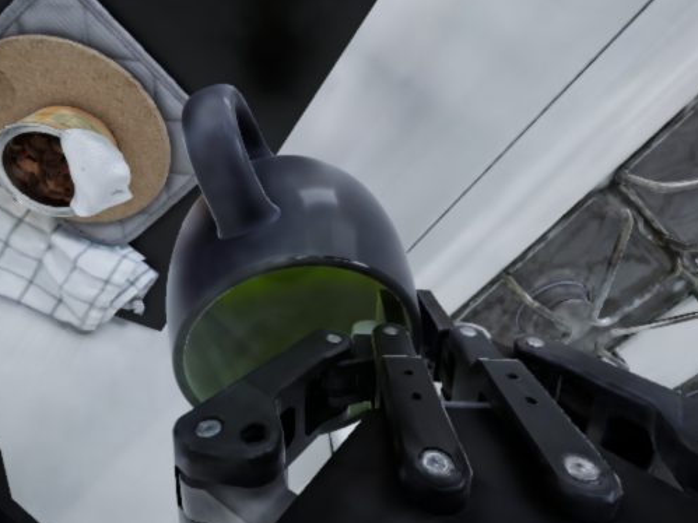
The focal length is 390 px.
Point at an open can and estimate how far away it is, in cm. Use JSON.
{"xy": [94, 150], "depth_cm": 32.9}
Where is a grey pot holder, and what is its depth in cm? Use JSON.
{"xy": [42, 3], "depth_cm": 32.7}
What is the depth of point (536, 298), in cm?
40.2
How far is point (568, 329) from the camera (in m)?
0.368
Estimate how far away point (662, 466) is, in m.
0.086
